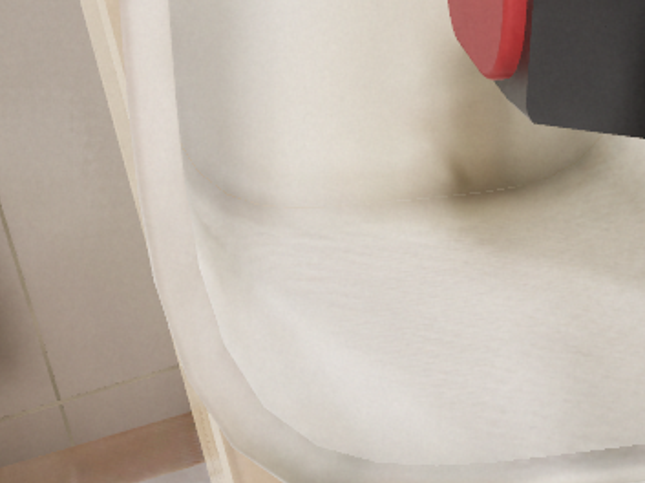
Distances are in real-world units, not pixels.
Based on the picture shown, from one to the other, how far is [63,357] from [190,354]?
0.951m

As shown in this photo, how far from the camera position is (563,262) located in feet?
0.823

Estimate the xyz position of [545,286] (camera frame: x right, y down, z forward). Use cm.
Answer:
(4.1, 0.8, 24.0)

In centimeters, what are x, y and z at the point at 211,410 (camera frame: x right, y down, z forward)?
(-1.5, 2.2, 16.5)

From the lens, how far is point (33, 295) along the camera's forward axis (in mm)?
1066

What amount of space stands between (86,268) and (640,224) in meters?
0.853

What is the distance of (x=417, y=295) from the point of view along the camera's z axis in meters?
0.236

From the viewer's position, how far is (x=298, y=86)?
272mm

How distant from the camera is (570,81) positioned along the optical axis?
0.449ft

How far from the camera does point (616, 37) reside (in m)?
0.133

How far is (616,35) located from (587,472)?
0.235 ft

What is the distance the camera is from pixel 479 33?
0.148 metres

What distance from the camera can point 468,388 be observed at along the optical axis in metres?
0.200

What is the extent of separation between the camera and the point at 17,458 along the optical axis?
1.099m

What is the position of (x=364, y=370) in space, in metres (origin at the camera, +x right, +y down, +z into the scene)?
(0.007, 0.021, 0.204)
